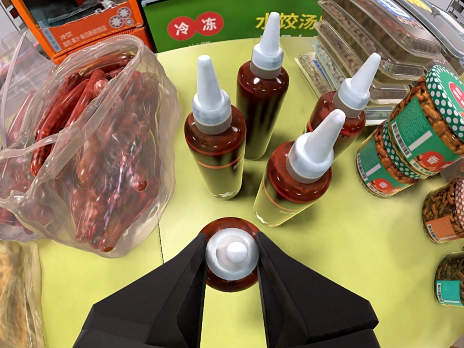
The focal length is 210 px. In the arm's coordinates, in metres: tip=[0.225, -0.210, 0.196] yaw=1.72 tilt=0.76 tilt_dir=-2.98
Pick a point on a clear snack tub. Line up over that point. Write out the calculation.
Clear snack tub: pixel (320, 87)
Where the gripper would land: (234, 246)
Gap right in the image ≈ 0.153 m
Gap up in the image ≈ 0.245 m
Image right, in the arm's axes = (cos(yaw), sin(yaw)) = (cos(1.72), sin(1.72)) = (-0.149, 0.989)
Image up, in the arm's axes = (-sin(yaw), cos(yaw)) = (-0.989, -0.149)
Move = gap right × image right + gap up × image up = 0.153 × (-0.149, 0.989) + 0.245 × (-0.989, -0.149) = (-0.265, 0.115) m
New position = tip + move = (0.225, -0.210) + (-0.265, 0.115) = (-0.040, -0.095) m
Distance to move = √((-0.265)² + 0.115²) = 0.289 m
Already lined up (within 0.02 m)? 0.289 ≥ 0.02, so no
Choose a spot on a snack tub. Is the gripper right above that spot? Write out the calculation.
Snack tub: pixel (391, 33)
Where the gripper would land: (234, 246)
Gap right in the image ≈ 0.172 m
Gap up in the image ≈ 0.180 m
Image right, in the arm's axes = (cos(yaw), sin(yaw)) = (cos(1.72), sin(1.72)) = (-0.149, 0.989)
Image up, in the arm's axes = (-sin(yaw), cos(yaw)) = (-0.989, -0.149)
Move = gap right × image right + gap up × image up = 0.172 × (-0.149, 0.989) + 0.180 × (-0.989, -0.149) = (-0.204, 0.143) m
New position = tip + move = (0.225, -0.210) + (-0.204, 0.143) = (0.021, -0.067) m
Distance to move = √((-0.204)² + 0.143²) = 0.249 m
Lined up (within 0.02 m)? 0.249 ≥ 0.02, so no
